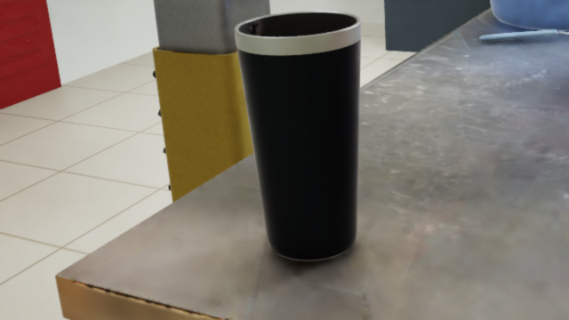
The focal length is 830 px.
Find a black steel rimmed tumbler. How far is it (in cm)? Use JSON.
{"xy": [276, 69], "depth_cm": 55.0}
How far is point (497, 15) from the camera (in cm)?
130.1
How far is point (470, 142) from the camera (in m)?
0.818
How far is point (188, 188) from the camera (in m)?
1.395
